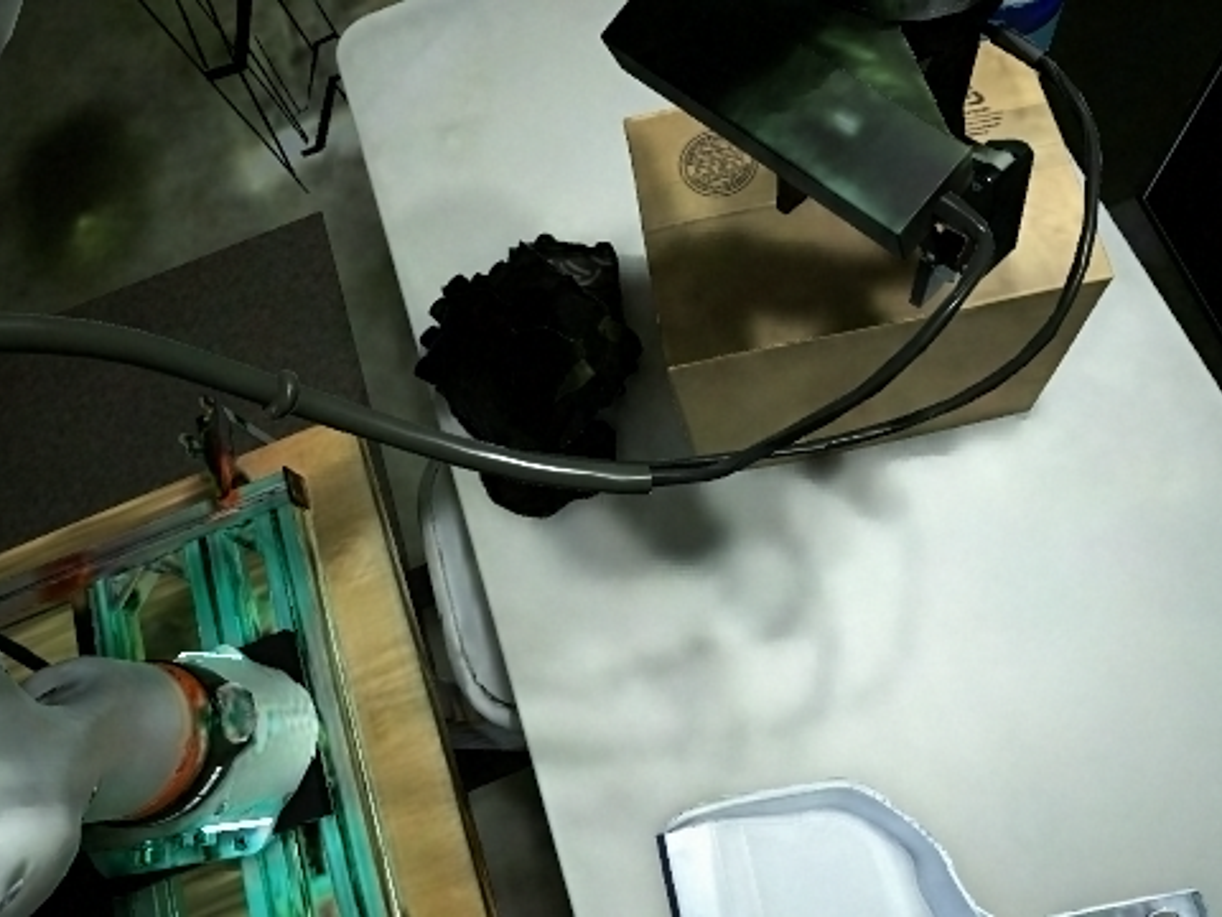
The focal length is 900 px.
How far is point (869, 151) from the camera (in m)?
0.29
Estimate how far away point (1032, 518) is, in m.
0.70
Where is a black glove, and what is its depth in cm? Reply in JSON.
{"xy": [530, 365], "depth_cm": 71.4}
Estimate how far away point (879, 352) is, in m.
0.57
